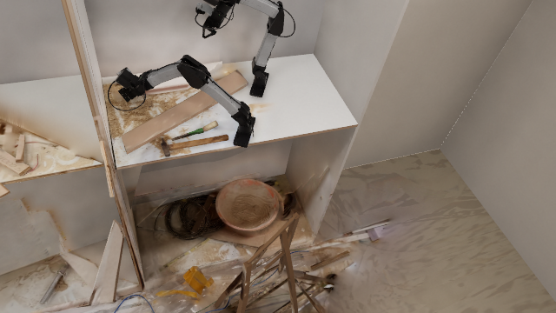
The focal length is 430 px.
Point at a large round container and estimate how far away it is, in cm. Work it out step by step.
Pixel: (238, 204)
Edge pixels: (215, 204), (278, 204)
Apparent size = 278 - 215 = 63 px
Physical size: about 44.6 cm
Distance from the camera = focal length * physical size / apparent size = 430 * 44.6 / 63 = 304.4 cm
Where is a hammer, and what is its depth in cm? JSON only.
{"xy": [184, 143], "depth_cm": 193.4}
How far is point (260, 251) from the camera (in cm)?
199.5
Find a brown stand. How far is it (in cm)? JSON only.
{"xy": [285, 236], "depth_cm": 211.3}
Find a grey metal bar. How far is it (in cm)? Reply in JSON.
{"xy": [62, 272], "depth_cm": 265.6}
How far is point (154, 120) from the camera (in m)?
2.003
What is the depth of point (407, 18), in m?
2.601
